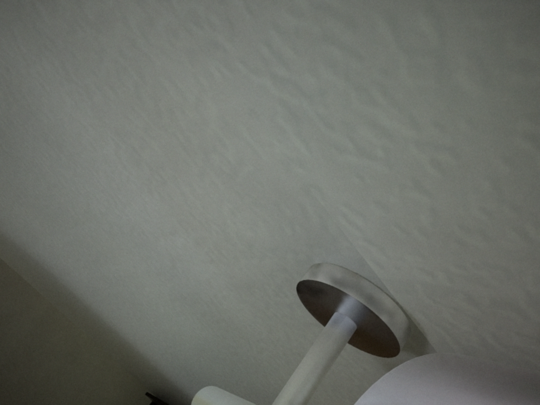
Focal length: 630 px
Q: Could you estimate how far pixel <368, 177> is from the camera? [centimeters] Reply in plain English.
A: Looking through the camera, pixel <368, 177> is about 19.0 centimeters away.
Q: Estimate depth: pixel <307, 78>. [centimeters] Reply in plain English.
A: Pixel <307, 78> has a depth from the camera of 17.2 centimeters.
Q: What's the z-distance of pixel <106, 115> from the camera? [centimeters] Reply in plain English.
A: From the lens, pixel <106, 115> is about 27.9 centimeters away.
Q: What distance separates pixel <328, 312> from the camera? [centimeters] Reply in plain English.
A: Pixel <328, 312> appears at a camera distance of 26.5 centimeters.
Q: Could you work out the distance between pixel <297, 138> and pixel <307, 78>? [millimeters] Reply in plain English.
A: Between pixel <297, 138> and pixel <307, 78>, the distance is 29 millimeters.
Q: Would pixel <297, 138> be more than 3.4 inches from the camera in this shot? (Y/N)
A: Y
